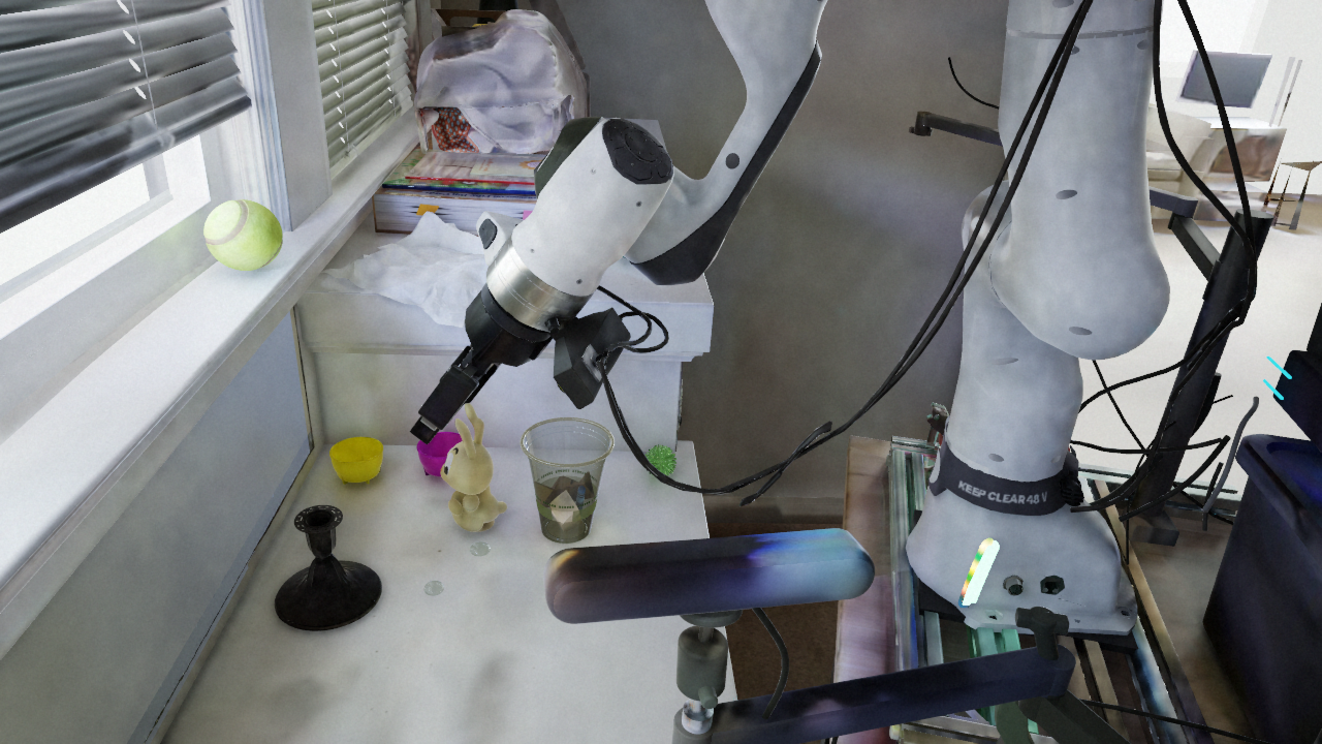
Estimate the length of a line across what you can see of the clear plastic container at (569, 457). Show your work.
True span ≈ 12.8 cm
Opposite edges: (561, 417), (589, 533)
Span in the image = √((589 − 561)² + (533 − 417)²) = 119 px
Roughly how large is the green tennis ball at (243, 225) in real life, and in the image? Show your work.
True span ≈ 6.2 cm
Opposite edges: (243, 199), (243, 270)
Span in the image = 270 − 199 = 71 px
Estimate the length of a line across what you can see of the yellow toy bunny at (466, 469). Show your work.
True span ≈ 5.4 cm
Opposite edges: (441, 477), (492, 462)
Span in the image = √((492 − 441)² + (477 − 462)²) = 53 px
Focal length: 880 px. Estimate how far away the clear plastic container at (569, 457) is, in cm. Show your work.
Distance from the camera = focal length × true span / span in the image = 880 × 12.8 / 119 = 94.7 cm
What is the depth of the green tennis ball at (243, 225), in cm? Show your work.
Distance from the camera = focal length × true span / span in the image = 880 × 6.2 / 71 = 76.8 cm
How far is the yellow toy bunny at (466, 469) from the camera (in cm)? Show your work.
Distance from the camera = focal length × true span / span in the image = 880 × 5.4 / 53 = 89.7 cm
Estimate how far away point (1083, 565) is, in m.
0.833
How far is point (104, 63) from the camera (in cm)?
58.9
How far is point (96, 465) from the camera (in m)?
0.515
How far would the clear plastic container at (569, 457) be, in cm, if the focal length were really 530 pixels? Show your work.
Distance from the camera = focal length × true span / span in the image = 530 × 12.8 / 119 = 57.0 cm
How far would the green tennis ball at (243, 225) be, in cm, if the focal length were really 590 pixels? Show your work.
Distance from the camera = focal length × true span / span in the image = 590 × 6.2 / 71 = 51.5 cm
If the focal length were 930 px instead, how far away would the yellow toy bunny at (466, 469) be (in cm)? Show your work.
Distance from the camera = focal length × true span / span in the image = 930 × 5.4 / 53 = 94.8 cm
